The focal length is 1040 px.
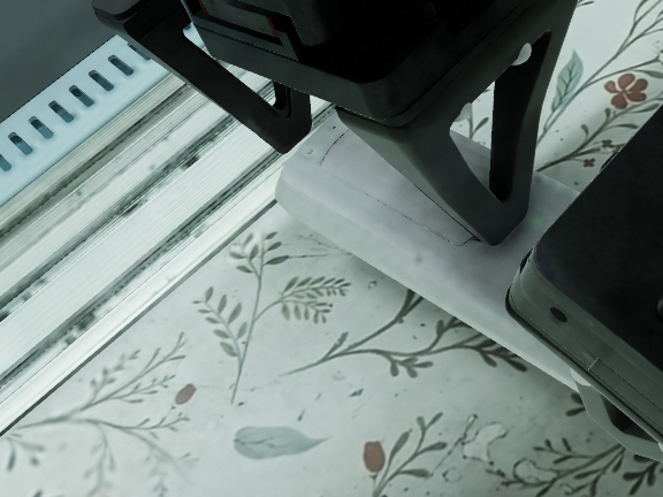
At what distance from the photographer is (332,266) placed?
36.9 cm

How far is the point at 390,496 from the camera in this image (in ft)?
1.040

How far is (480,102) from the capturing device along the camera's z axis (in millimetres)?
397

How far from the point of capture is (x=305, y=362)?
34.9cm

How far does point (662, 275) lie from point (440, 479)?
0.538 ft

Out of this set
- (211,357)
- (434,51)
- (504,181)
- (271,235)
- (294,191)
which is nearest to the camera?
(434,51)

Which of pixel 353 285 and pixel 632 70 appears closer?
pixel 353 285

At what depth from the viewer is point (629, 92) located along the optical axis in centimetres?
38.4

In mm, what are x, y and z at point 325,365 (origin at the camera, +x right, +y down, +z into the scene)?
(-2, 39, 347)

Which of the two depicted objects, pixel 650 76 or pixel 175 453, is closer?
pixel 175 453

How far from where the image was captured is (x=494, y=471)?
0.315 m

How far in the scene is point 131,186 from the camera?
41.0cm

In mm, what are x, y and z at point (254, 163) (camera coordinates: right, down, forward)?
(-30, -33, 404)

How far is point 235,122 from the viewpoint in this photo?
16.65 inches

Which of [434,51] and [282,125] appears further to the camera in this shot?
[282,125]

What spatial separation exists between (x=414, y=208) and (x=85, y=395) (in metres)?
0.139

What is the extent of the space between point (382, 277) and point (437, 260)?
7.3cm

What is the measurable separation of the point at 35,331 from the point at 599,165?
8.40 inches

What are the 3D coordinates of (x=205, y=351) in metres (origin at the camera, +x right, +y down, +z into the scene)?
(-0.044, 0.036, 0.360)

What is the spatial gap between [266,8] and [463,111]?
0.049 metres

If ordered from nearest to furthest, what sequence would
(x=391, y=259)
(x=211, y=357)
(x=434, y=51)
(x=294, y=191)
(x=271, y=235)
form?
(x=434, y=51)
(x=391, y=259)
(x=294, y=191)
(x=211, y=357)
(x=271, y=235)

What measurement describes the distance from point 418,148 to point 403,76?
1.9cm

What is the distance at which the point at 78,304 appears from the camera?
0.383 meters
